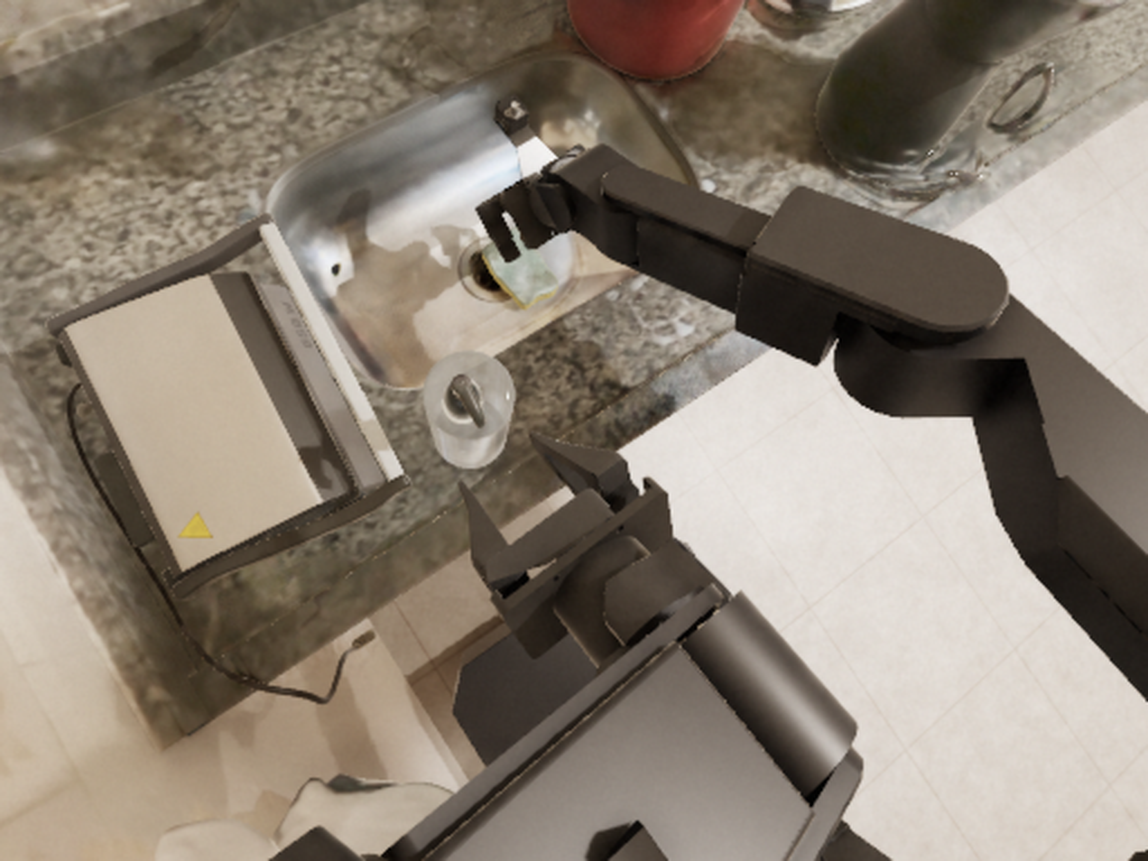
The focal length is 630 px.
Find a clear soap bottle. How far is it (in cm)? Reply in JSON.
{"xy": [467, 436], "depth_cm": 50.2}
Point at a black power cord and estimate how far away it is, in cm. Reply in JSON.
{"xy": [321, 700], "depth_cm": 59.3}
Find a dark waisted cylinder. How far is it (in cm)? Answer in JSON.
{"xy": [895, 117], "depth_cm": 70.3}
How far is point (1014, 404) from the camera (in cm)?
42.2
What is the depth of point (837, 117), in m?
0.743
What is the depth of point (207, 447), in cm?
52.3
